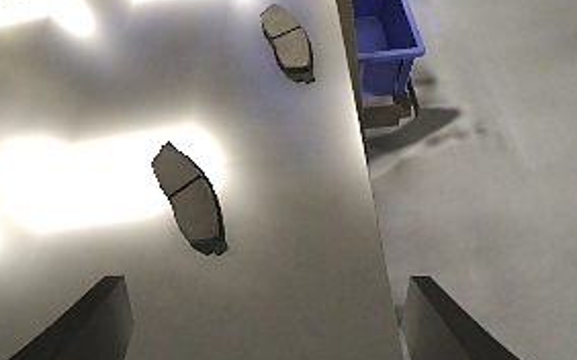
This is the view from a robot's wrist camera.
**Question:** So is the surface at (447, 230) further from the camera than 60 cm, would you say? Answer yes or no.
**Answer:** yes

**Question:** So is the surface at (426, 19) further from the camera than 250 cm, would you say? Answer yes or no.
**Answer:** no

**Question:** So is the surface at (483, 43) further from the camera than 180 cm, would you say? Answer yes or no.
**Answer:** no

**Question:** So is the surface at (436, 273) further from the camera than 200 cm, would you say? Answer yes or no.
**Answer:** no

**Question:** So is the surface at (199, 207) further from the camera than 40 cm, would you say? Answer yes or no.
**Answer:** no

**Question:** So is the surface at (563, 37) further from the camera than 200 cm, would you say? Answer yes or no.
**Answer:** no

